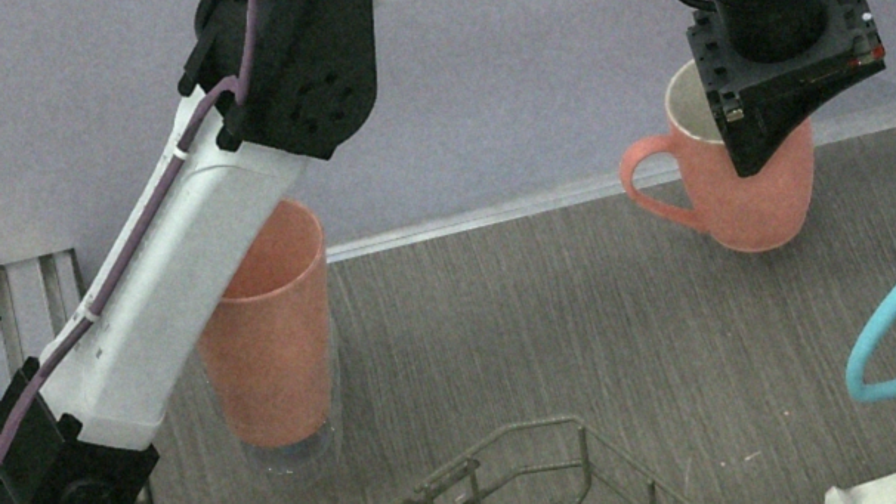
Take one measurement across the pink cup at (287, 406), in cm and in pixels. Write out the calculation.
Physical span ~ 7.3 cm
Opposite edges: (215, 424), (339, 395)
Apparent span = sqrt((339 - 215)**2 + (424 - 395)**2) = 127 px
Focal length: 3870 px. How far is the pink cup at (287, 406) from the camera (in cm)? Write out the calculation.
Depth = focal length * physical span / apparent span = 3870 * 7.3 / 127 = 222.4 cm
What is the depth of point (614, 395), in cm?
224.6
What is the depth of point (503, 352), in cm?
228.4
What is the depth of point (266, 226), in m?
2.18
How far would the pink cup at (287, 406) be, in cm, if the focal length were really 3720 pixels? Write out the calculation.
Depth = focal length * physical span / apparent span = 3720 * 7.3 / 127 = 213.8 cm
